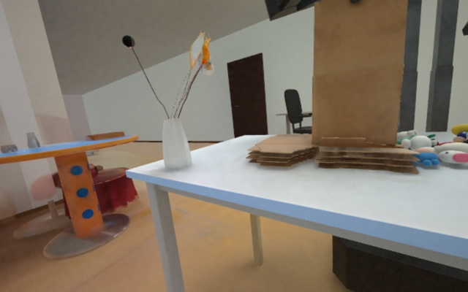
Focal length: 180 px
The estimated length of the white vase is 0.121 m.
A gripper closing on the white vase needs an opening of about 0.059 m.
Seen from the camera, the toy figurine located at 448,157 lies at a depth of 0.294 m.
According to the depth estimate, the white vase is 0.439 m from the camera.
